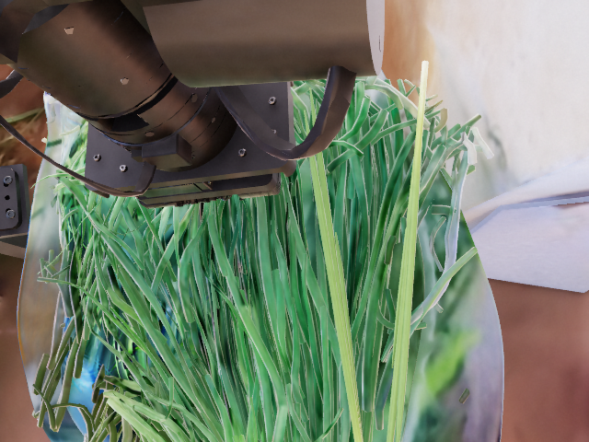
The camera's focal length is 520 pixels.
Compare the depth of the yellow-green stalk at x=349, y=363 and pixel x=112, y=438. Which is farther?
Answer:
pixel x=112, y=438
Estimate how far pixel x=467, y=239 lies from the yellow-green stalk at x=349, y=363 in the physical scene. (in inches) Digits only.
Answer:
6.6
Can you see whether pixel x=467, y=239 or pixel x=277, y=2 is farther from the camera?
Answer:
pixel x=467, y=239
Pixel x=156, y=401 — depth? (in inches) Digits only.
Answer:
16.7
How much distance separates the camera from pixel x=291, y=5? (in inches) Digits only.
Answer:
5.1
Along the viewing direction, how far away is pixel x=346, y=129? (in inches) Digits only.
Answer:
17.1
